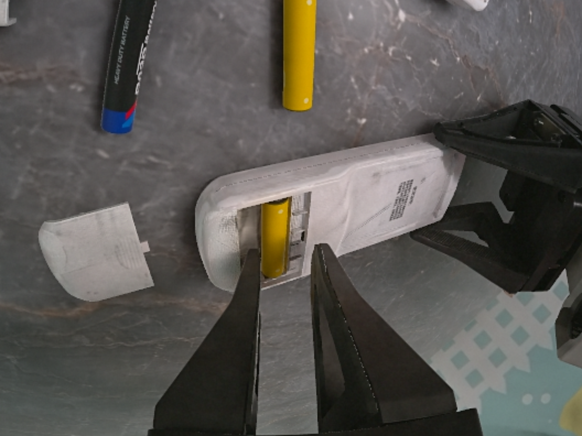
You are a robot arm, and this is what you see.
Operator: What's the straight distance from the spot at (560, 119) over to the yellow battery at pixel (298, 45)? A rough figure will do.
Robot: Roughly 16 cm.
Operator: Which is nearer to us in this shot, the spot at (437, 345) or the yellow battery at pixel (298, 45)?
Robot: The yellow battery at pixel (298, 45).
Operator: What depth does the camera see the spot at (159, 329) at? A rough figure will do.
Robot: Roughly 17 cm.
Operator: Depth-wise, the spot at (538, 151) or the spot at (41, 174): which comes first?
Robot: The spot at (41, 174).
